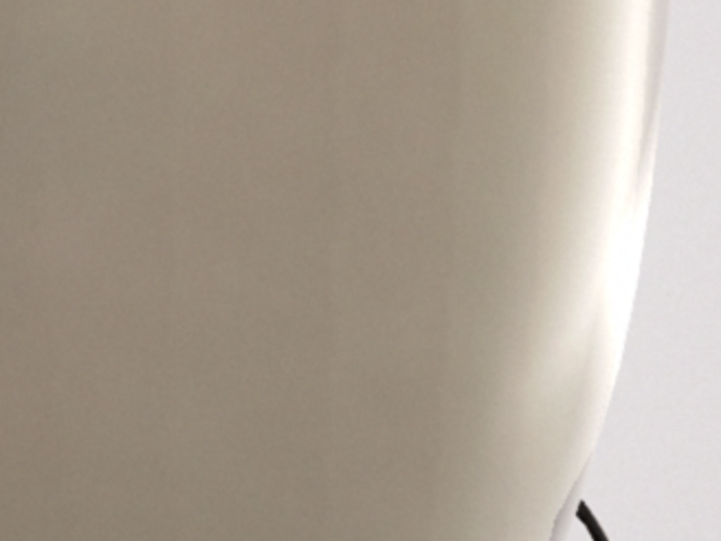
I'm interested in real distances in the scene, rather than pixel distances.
| Distance (pixel (x=229, y=174), pixel (x=423, y=155)) | 11 mm |
| pixel (x=350, y=291) depth estimate | 77 mm |
| measured depth of pixel (x=135, y=137) | 72 mm |
| estimated depth of pixel (x=423, y=155) | 77 mm |
